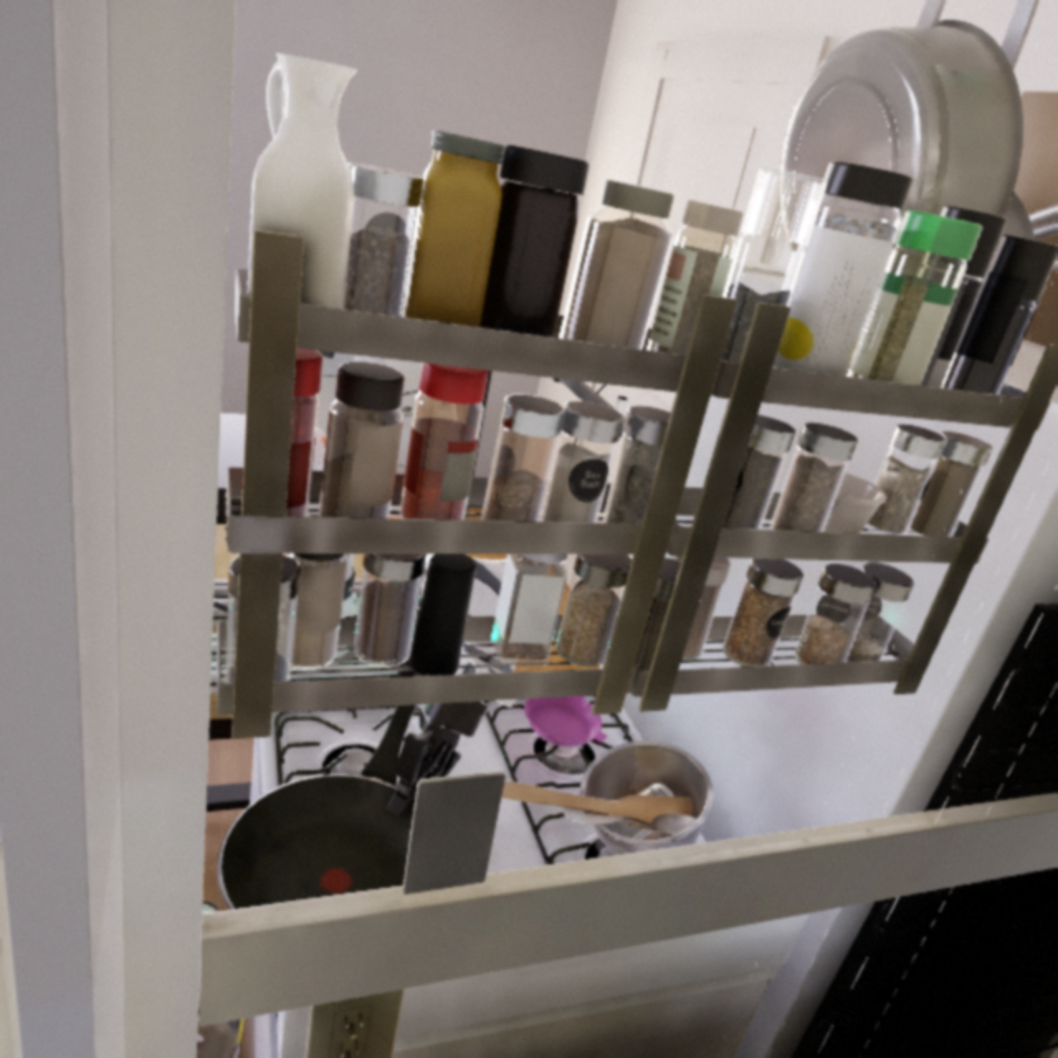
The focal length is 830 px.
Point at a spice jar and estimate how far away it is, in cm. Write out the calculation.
Pixel: (746, 627)
Edge pixels: (732, 617), (781, 634)
Apparent span = sqrt((781 - 732)^2 + (634 - 617)^2) = 52 px
Real span: about 4.4 cm
Distance from the camera = focal length * real span / apparent span = 830 * 4.4 / 52 = 70.2 cm
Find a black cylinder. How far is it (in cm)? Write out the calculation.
Pixel: (437, 599)
Edge pixels: (419, 610), (467, 619)
Apparent span = sqrt((467 - 419)^2 + (619 - 610)^2) = 49 px
Real span: about 3.5 cm
Distance from the camera = focal length * real span / apparent span = 830 * 3.5 / 49 = 59.3 cm
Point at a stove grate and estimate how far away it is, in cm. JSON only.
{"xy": [290, 718], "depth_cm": 123.1}
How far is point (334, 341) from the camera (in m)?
0.471
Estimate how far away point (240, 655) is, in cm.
53.6
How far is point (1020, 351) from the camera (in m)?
1.093
